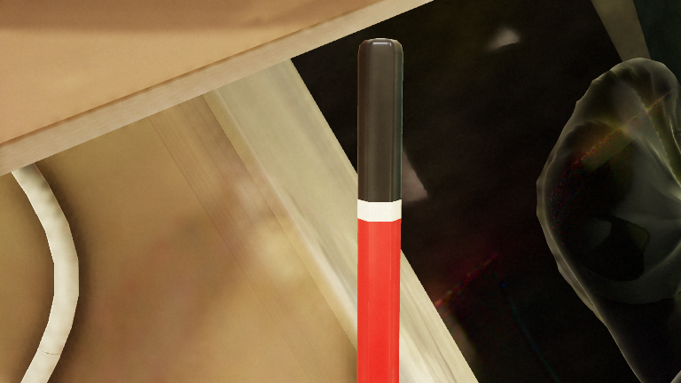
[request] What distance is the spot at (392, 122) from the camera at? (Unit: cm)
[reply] 9.4 centimetres
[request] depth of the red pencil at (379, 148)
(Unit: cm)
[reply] 9.5 centimetres
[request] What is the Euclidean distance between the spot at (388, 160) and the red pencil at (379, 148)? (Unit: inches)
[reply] 0.1 inches
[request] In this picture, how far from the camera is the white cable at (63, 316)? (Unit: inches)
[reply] 3.9 inches
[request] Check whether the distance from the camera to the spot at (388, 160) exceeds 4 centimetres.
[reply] yes
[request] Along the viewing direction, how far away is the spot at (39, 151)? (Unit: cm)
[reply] 7.9 centimetres
